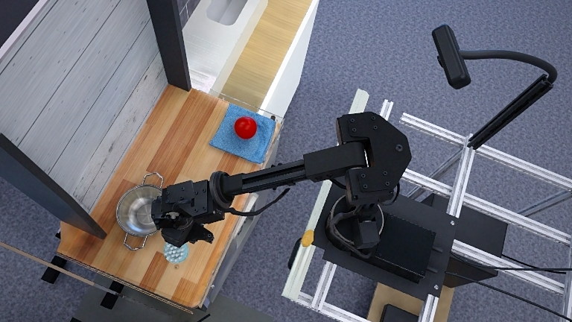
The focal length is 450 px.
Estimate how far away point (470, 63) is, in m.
1.792
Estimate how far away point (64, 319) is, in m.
1.299
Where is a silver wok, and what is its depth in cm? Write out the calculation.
Pixel: (137, 215)
Edges: (137, 249), (140, 184)
Size in the image = √((140 − 137)² + (249 − 184)²) = 65 px
Real size ≈ 11.7 cm
Depth = focal length × real size ÷ size in the image = 450 × 11.7 ÷ 65 = 81.0 cm
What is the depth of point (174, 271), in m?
0.802
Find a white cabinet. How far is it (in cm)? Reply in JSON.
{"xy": [301, 41], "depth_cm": 122.3}
